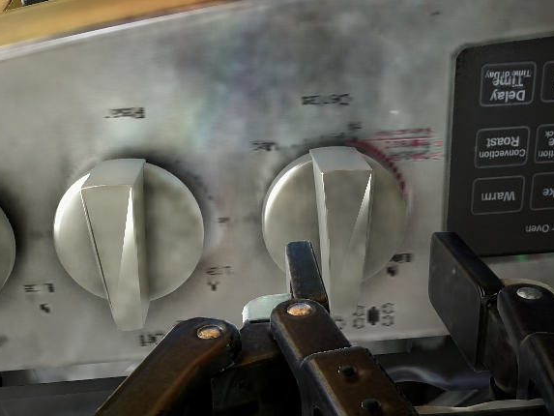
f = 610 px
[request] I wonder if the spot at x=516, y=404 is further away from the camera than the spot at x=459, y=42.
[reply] no
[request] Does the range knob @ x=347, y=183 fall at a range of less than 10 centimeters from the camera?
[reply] no
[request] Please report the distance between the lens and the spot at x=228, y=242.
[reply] roughly 22.9 centimeters
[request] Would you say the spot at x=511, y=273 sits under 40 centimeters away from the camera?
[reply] yes
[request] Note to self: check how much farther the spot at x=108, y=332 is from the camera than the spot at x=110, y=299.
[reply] roughly 4.2 centimeters
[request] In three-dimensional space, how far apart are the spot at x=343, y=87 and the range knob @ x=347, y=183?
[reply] roughly 4.2 centimeters
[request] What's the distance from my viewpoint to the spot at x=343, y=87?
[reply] roughly 21.3 centimeters
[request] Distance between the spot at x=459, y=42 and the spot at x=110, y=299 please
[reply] roughly 14.5 centimeters
